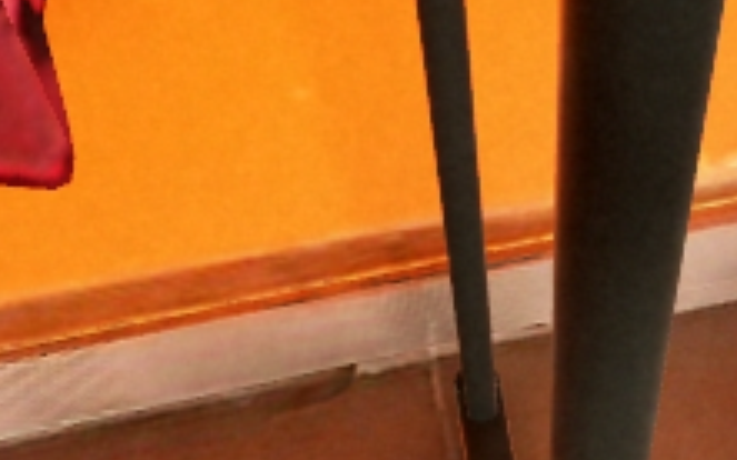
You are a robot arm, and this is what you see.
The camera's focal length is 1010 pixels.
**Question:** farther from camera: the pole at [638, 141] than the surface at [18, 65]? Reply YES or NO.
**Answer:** NO

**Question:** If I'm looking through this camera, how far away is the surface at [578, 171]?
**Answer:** approx. 15.1 centimetres

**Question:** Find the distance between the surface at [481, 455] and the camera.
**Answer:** approx. 71.2 centimetres

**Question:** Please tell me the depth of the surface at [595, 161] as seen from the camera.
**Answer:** approx. 14.7 centimetres

